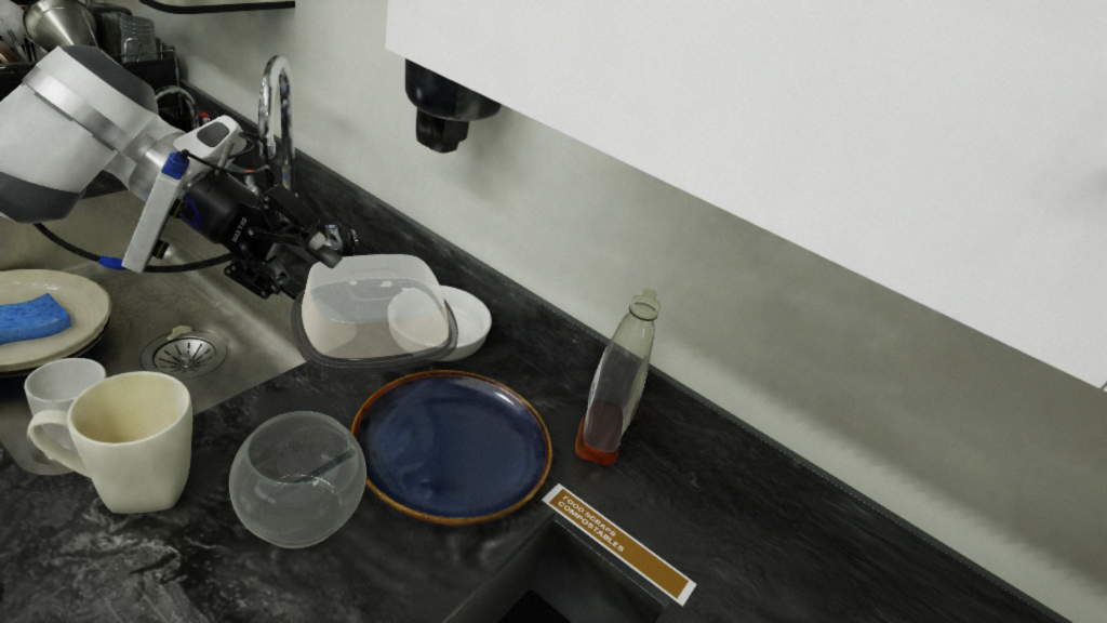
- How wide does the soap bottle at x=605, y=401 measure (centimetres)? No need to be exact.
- Around 6 cm, I'd say.
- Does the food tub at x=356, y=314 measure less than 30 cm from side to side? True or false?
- true
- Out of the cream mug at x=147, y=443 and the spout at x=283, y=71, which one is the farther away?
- The spout is further.
